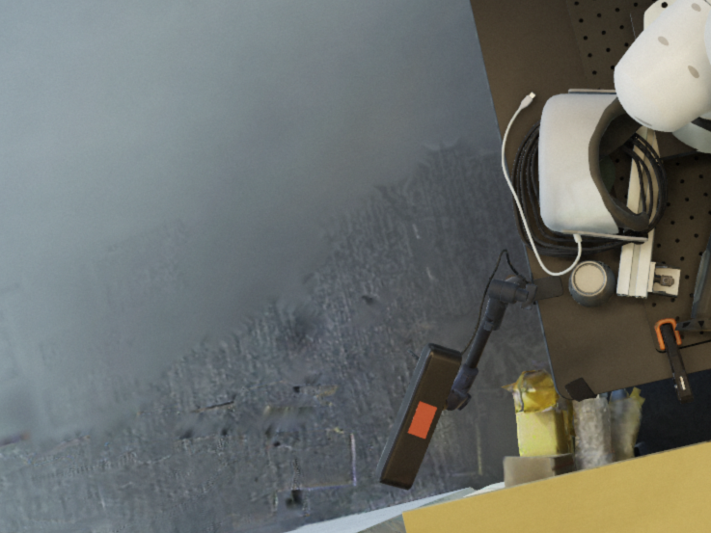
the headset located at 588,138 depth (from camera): 1.63 meters
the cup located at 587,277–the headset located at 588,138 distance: 0.19 meters
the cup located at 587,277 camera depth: 1.70 meters
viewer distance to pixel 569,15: 1.81 meters
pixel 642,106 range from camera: 1.34 meters
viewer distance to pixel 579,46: 1.79 meters
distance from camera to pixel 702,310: 1.68 meters
